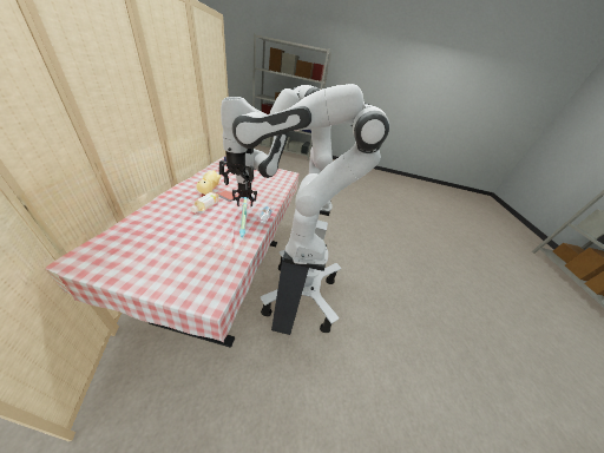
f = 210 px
- the point at x=278, y=146 z-depth: 40 inches
- the point at x=115, y=102 z-depth: 43 inches
- the point at x=85, y=4 z-depth: 35 inches
- the point at x=159, y=107 z-depth: 53 inches
